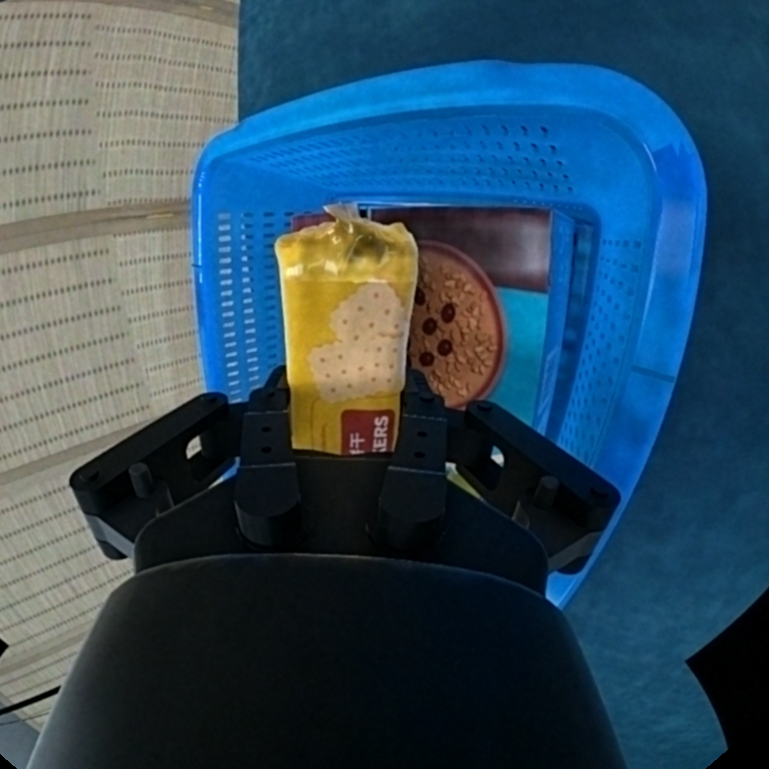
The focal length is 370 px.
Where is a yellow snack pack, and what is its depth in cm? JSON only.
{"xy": [362, 266], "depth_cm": 10.8}
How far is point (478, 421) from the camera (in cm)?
10.7
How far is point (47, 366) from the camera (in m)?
0.593
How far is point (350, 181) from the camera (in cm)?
22.7
